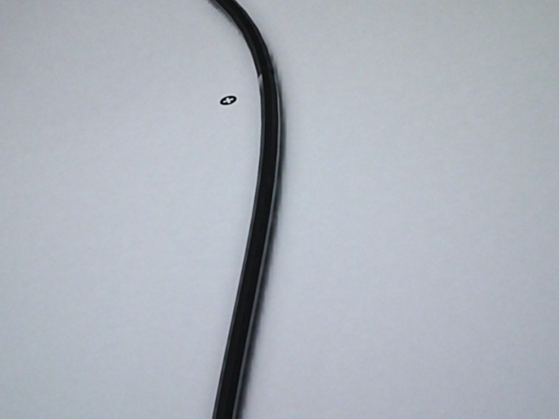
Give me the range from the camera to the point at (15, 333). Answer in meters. 0.582
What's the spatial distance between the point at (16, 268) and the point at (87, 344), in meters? 0.046
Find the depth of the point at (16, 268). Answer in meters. 0.606
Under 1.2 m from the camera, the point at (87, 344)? Yes
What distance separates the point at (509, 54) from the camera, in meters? 0.638
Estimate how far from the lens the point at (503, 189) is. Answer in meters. 0.584
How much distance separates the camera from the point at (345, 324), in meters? 0.552
